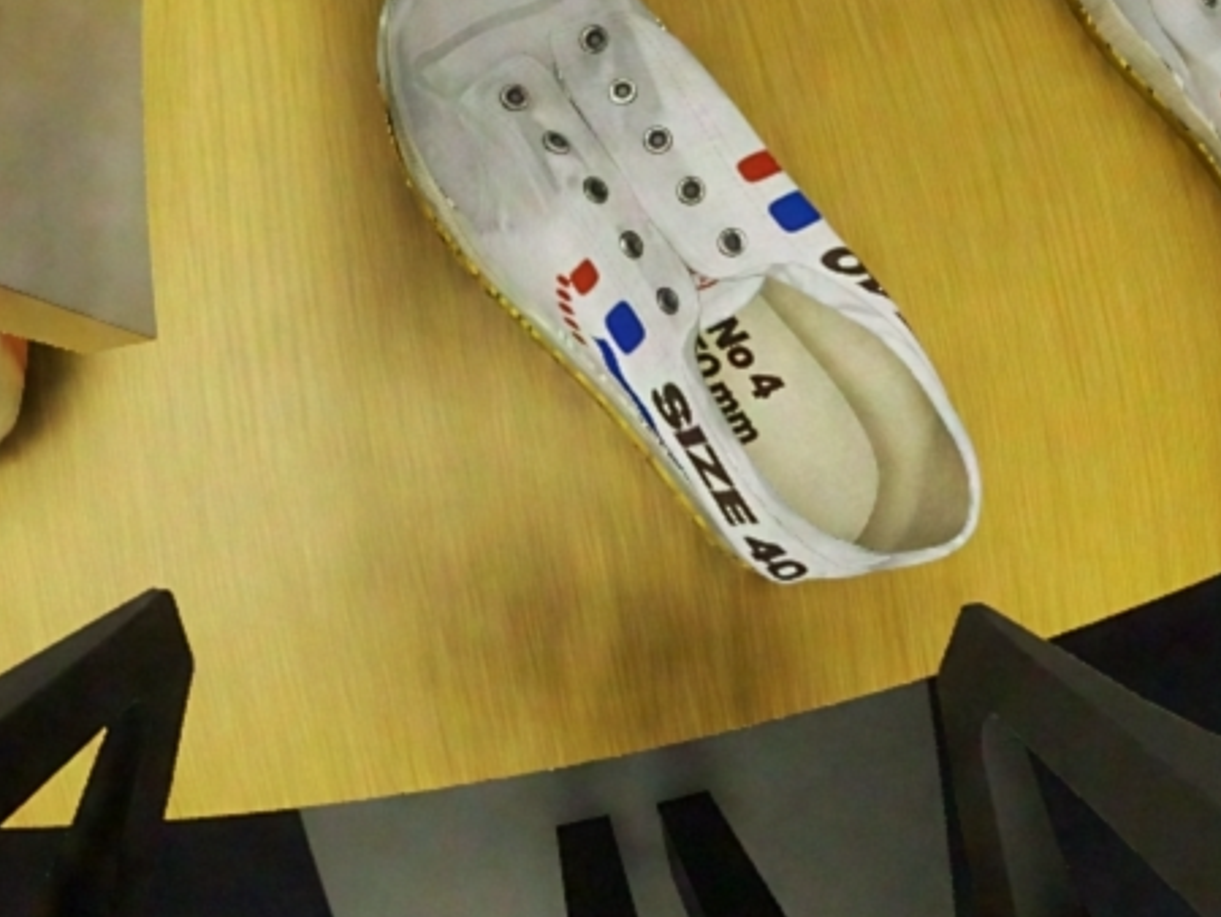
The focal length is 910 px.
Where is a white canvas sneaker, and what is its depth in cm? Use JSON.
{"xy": [777, 386], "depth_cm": 28.0}
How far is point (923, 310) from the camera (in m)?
0.308
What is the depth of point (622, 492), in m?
0.297
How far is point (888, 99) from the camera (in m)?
0.313
